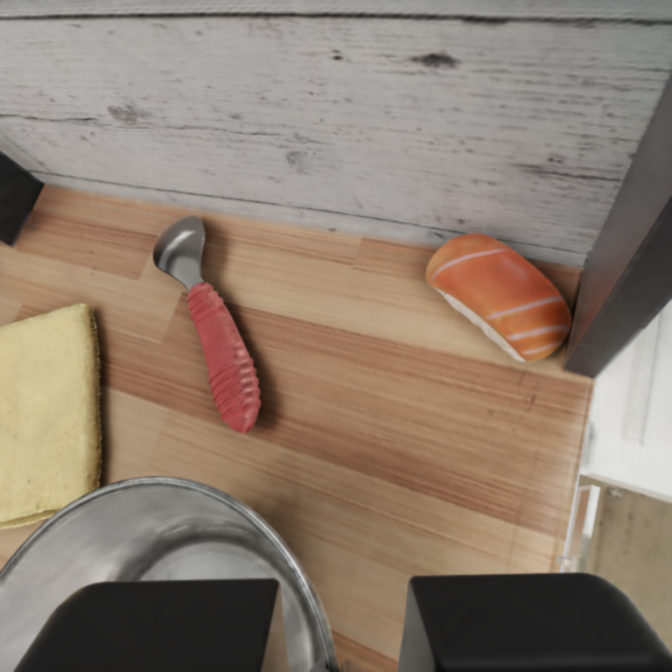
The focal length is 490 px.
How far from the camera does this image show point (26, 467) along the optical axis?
246 millimetres

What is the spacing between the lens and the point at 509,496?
0.191m

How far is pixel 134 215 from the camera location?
0.959ft

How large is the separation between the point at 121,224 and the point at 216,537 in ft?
0.648

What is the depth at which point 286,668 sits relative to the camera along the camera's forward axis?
0.051 metres

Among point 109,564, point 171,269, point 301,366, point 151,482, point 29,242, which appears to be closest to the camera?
point 151,482

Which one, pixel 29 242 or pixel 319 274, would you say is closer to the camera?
pixel 319 274

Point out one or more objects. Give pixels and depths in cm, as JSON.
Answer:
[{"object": "spoon", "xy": [244, 403], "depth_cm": 21.6}]

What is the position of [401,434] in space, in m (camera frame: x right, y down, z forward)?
(0.028, 0.042, 0.210)

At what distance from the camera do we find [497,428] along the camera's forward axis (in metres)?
0.200

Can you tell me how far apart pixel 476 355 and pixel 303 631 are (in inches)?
4.94

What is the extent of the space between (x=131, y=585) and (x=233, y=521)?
0.464 ft

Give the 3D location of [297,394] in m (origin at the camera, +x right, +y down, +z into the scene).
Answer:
(-0.018, 0.027, 0.228)

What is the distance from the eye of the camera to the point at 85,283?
0.936 feet

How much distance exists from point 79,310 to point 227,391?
108 mm

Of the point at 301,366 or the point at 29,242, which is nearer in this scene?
the point at 301,366

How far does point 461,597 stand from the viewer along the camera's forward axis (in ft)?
0.142

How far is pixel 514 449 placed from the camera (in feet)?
0.643
